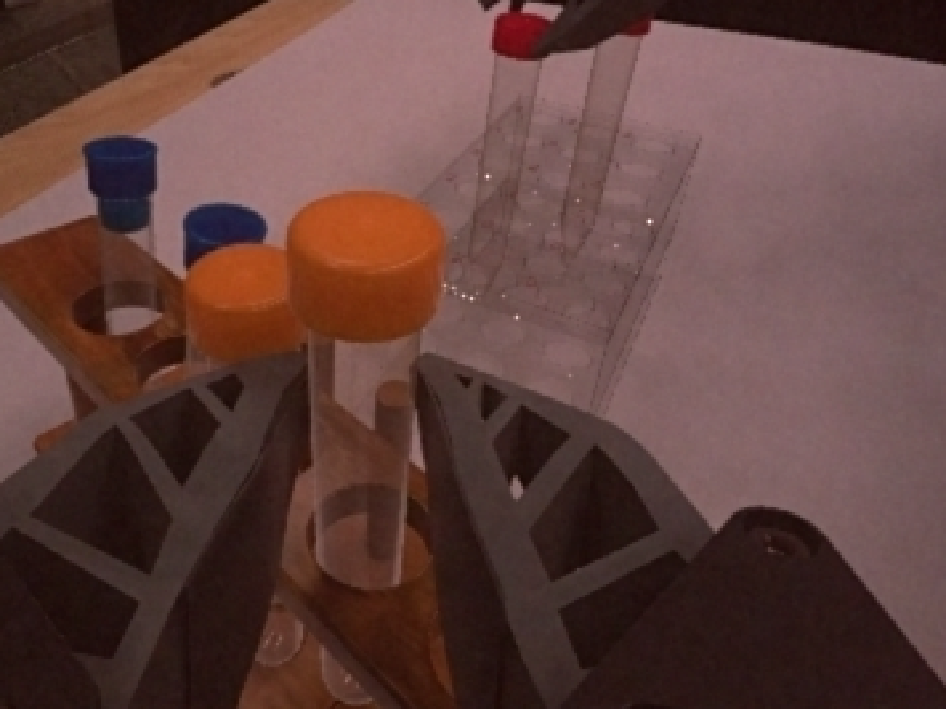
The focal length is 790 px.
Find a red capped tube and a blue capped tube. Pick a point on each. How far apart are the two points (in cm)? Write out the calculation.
Red capped tube: at (604, 112), depth ≈ 31.6 cm
Blue capped tube: at (120, 253), depth ≈ 18.6 cm
Offset in the image plane ≈ 15.8 cm
Depth offset = 31.6 − 18.6 = 13.0 cm
Distance = √(offset in the image plane² + depth offset²) = √(15.8² + 13.0²) = 20.5 cm
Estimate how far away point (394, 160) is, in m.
0.452
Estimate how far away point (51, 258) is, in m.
0.208
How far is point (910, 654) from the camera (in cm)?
5.1
